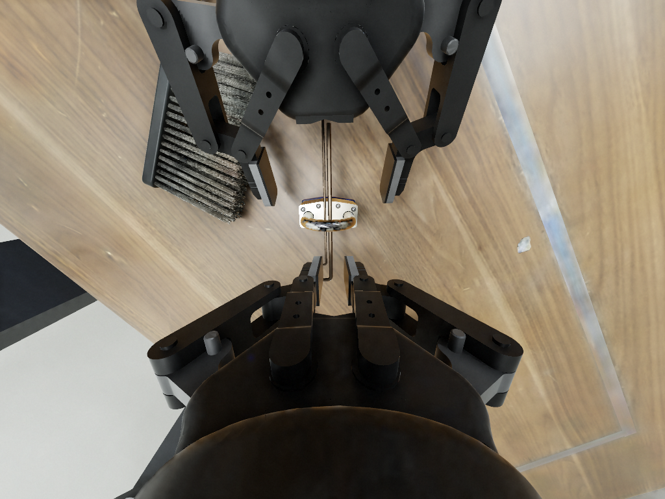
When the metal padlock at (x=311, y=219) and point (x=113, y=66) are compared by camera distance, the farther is point (x=113, y=66).
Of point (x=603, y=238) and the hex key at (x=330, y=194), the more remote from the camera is point (x=603, y=238).
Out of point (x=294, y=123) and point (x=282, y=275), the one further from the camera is point (x=282, y=275).
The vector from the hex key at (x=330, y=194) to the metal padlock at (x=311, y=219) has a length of 35 mm.
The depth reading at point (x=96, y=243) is 214 mm.
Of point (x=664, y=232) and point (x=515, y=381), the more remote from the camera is point (x=515, y=381).
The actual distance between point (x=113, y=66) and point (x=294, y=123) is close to 152 mm.
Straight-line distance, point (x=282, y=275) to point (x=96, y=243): 201 mm.
